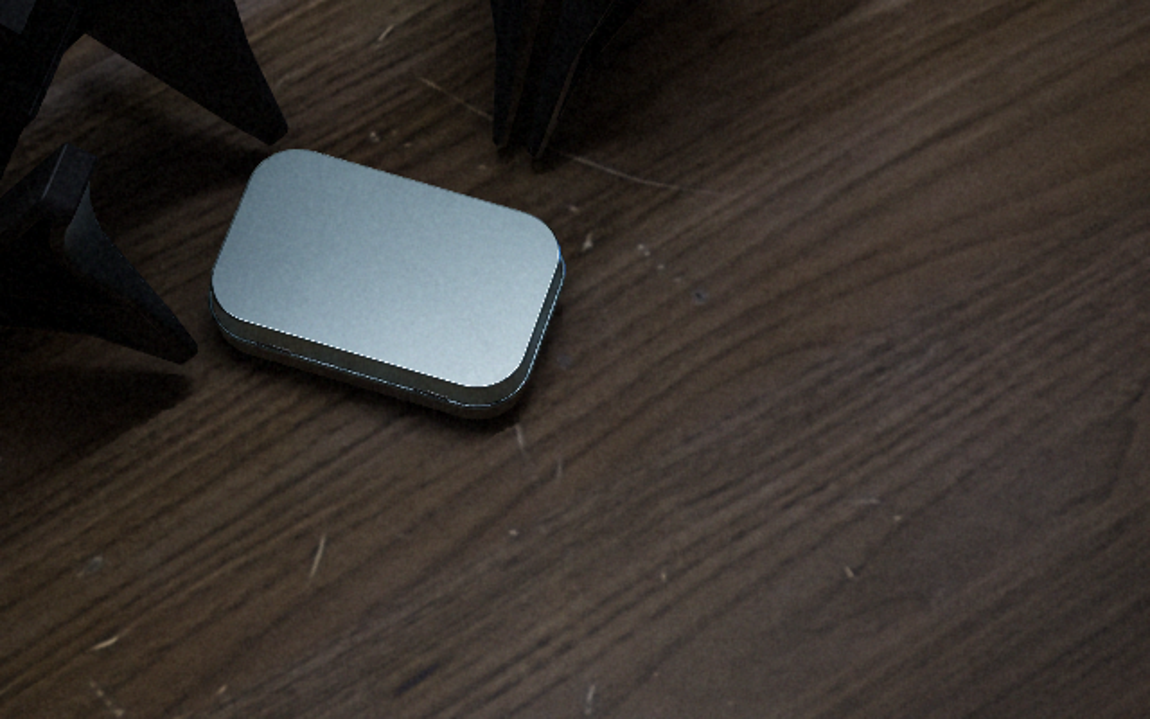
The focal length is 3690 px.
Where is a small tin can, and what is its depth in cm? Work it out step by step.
Pixel: (441, 284)
Endpoints: (226, 235), (547, 330)
Size in pixels = sqrt((547 - 226)^2 + (330 - 235)^2) = 335 px
Physical size ≈ 9.8 cm
Distance from the camera = focal length * physical size / size in pixels = 3690 * 9.8 / 335 = 107.9 cm
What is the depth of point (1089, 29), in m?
1.133
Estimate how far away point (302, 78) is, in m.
1.122
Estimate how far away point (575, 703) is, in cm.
103.4
